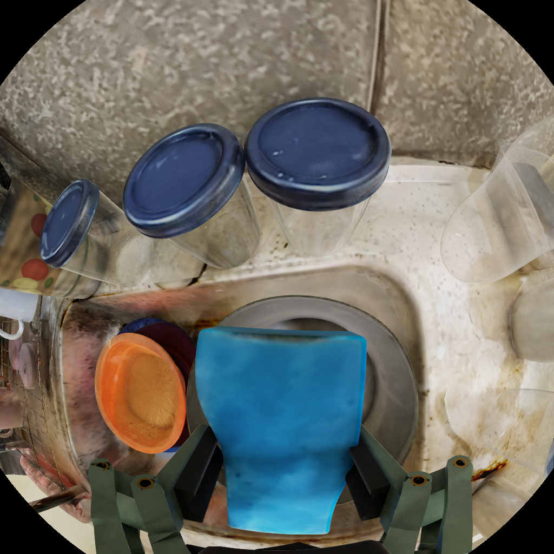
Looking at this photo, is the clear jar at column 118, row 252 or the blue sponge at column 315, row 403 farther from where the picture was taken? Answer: clear jar
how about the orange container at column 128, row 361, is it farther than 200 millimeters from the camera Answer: Yes
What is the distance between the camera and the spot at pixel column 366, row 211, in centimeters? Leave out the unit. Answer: 21.0
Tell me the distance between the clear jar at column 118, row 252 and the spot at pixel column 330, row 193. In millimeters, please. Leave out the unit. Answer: 185
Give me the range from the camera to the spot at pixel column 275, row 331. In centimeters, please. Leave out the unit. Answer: 10.2
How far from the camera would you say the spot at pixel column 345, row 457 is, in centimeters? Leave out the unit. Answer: 8.0
